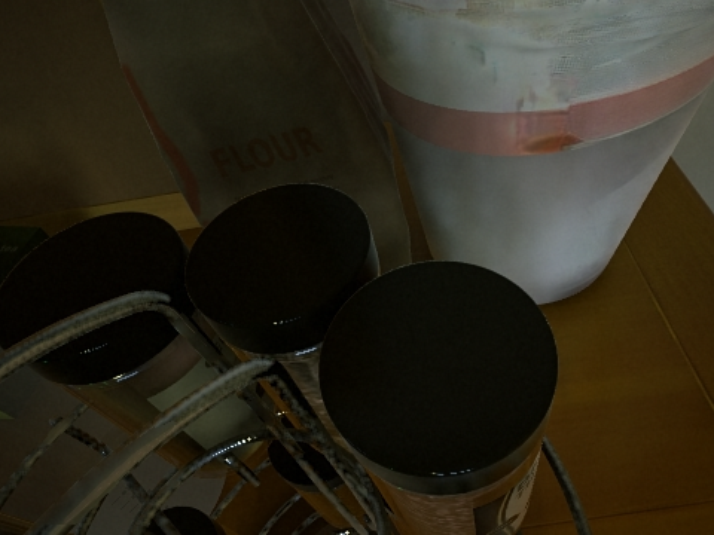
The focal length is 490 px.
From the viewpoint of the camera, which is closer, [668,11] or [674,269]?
[668,11]

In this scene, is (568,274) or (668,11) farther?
(568,274)

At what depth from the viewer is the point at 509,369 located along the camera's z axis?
8.4 centimetres

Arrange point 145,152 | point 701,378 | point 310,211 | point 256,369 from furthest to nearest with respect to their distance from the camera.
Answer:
point 145,152, point 701,378, point 310,211, point 256,369

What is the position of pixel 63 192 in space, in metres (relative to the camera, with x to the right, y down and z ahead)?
(-0.261, -0.067, 0.462)

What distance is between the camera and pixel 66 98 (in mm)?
401

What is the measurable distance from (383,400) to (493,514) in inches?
1.63

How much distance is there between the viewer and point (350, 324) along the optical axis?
0.319 feet

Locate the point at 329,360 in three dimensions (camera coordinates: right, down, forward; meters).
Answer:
(-0.005, 0.018, 0.093)

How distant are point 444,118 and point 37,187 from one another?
390 millimetres

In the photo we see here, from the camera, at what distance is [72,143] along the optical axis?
0.428m

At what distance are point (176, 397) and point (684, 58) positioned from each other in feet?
0.735

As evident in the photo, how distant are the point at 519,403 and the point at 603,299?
32.2 centimetres

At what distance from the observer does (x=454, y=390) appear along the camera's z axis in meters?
0.084

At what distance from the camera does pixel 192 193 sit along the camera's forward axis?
1.001 ft

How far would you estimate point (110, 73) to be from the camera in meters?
0.387

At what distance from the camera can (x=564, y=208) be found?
0.873 feet
